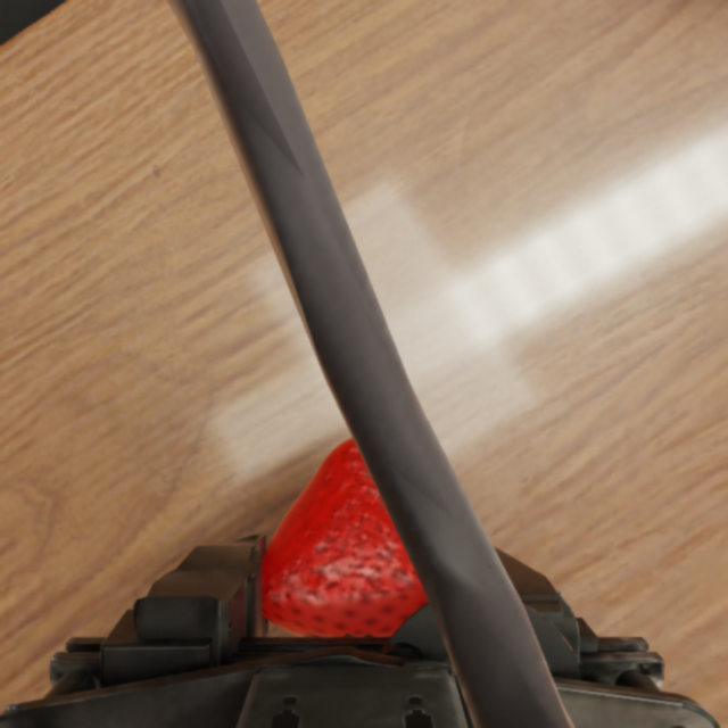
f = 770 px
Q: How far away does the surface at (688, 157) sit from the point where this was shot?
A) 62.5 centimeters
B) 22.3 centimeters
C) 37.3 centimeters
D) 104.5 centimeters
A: B) 22.3 centimeters
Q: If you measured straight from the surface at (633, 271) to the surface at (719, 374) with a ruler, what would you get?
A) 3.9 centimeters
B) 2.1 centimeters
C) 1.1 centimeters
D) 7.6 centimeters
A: A) 3.9 centimeters
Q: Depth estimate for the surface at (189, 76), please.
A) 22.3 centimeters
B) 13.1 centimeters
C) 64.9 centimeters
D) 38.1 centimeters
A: A) 22.3 centimeters
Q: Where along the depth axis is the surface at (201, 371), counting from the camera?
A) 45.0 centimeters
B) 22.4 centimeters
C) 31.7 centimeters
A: B) 22.4 centimeters
